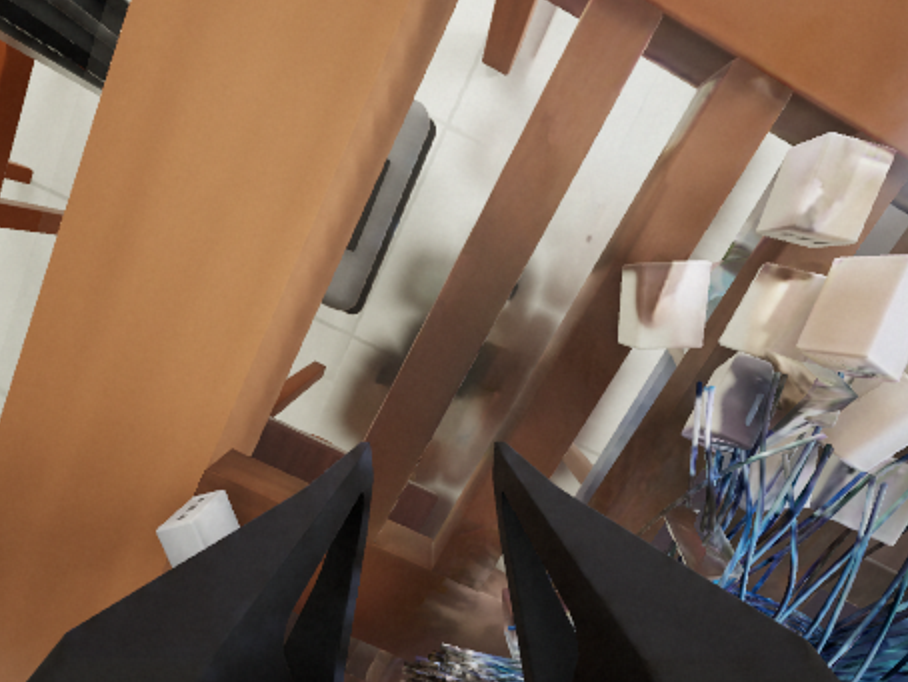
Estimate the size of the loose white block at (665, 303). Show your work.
Physical span ≈ 3.2 cm
Opposite edges: (665, 262), (665, 348)
Apparent span = 348 - 262 = 86 px
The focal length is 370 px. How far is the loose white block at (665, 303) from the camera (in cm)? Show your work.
Distance = focal length * physical span / apparent span = 370 * 3.2 / 86 = 13.8 cm
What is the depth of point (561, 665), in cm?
7.8
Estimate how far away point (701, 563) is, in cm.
13.7
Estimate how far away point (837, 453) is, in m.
0.138
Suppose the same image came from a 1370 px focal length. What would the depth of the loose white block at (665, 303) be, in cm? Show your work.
Distance = focal length * physical span / apparent span = 1370 * 3.2 / 86 = 51.0 cm
